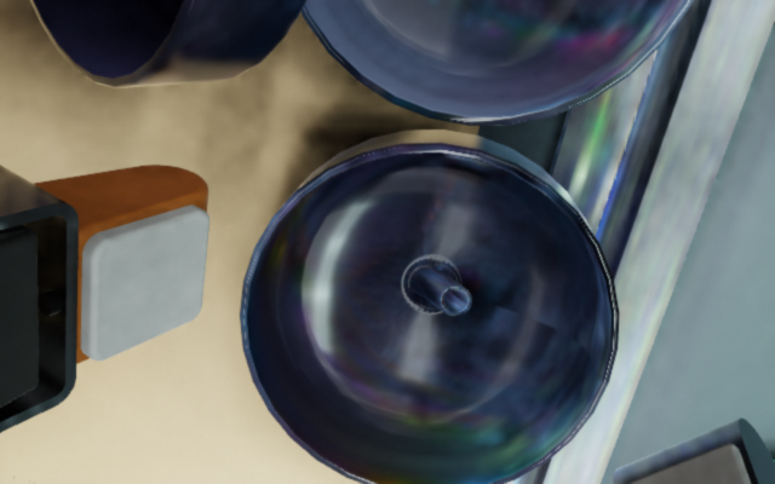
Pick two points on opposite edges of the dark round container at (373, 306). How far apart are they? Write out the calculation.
Actual size ≈ 7.5 cm
Opposite edges: (239, 306), (618, 306)
Apparent size = 618 − 239 = 379 px
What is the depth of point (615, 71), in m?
0.14
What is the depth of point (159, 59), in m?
0.12
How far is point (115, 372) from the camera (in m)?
0.20
